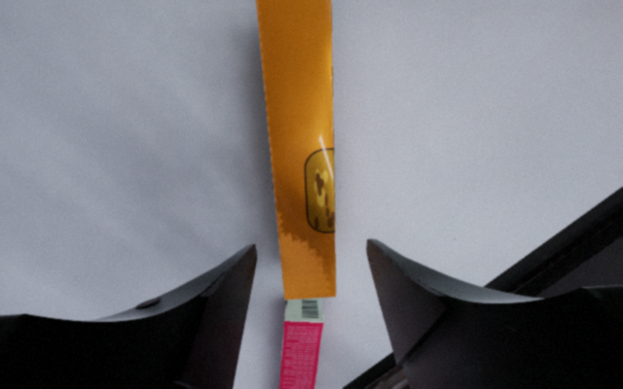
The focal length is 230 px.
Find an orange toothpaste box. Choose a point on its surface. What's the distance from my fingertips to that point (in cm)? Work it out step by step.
Where the fingertips would meet: at (309, 241), depth ≈ 13.9 cm
Orange toothpaste box: at (307, 148), depth ≈ 13.9 cm
Ahead = object depth - fingertip depth = 13.9 - 13.9 = 0.0 cm
Right of the fingertips ≈ -0.2 cm
Down from the fingertips ≈ -5.6 cm
Distance = √(ahead² + right² + down²) = √(0.0² + (-0.2)² + (-5.6)²) = 5.6 cm
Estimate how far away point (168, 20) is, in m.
0.15
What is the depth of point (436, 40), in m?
0.16
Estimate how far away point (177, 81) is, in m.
0.17
